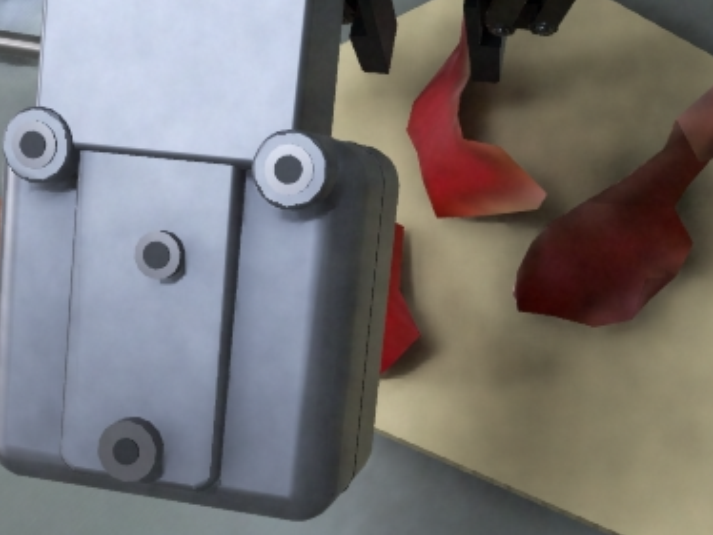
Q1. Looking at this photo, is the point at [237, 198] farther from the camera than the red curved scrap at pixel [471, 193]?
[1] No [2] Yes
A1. 1

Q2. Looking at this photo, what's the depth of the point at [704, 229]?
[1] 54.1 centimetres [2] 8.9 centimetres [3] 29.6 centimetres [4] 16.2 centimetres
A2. 3

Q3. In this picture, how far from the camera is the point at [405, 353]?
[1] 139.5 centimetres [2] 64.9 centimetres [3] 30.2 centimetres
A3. 3

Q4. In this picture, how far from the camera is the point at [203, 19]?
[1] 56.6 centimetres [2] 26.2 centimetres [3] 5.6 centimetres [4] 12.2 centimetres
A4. 4

